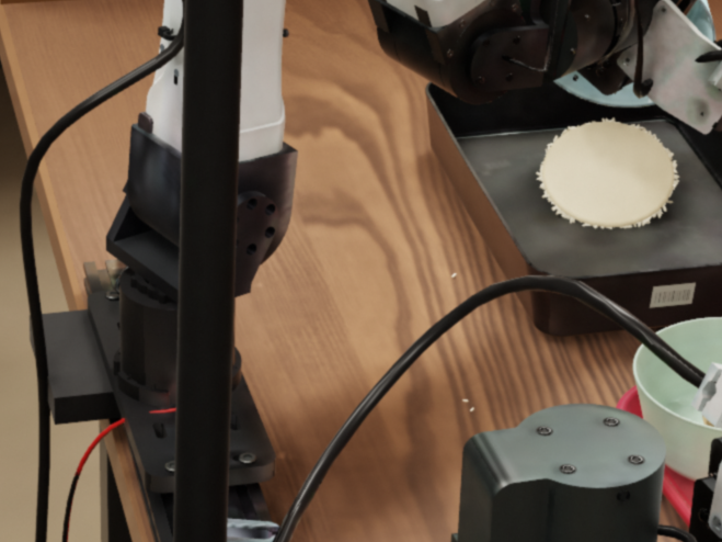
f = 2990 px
- farther from camera: the cream rice disc @ x=574, y=168 or pixel x=12, y=447?
- pixel x=12, y=447
- Estimate depth: pixel x=183, y=0.
- about 152cm
- How far do you reckon pixel x=183, y=0 is from pixel x=400, y=139?
- about 47cm
- If I'm looking through this camera, how far away is pixel x=142, y=406?
- about 161cm
- From the camera's viewpoint, is pixel x=90, y=520 closer in than pixel x=648, y=201? Reply YES or NO.
- NO
- From this vantage point, how far off is pixel x=382, y=316?
- about 178cm
- What's the depth to pixel x=400, y=139?
- about 198cm
